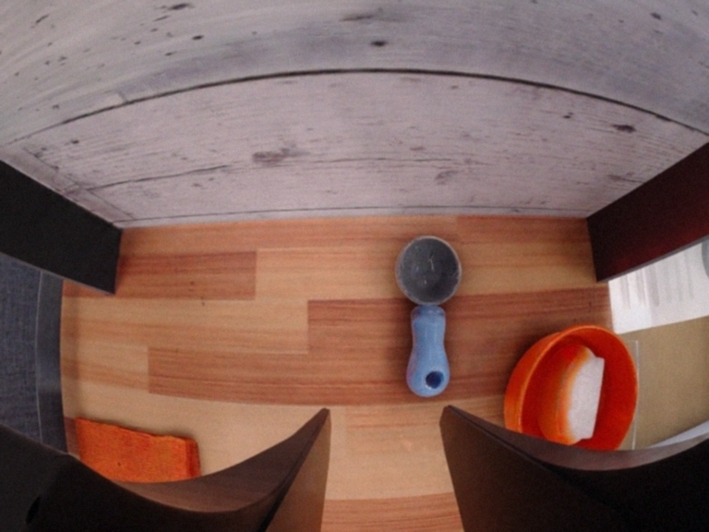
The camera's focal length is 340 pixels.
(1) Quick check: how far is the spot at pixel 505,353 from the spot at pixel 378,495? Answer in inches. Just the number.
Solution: 4.4
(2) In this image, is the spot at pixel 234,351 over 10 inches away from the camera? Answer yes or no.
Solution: No.
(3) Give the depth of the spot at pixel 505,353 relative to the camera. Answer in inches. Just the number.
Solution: 7.3
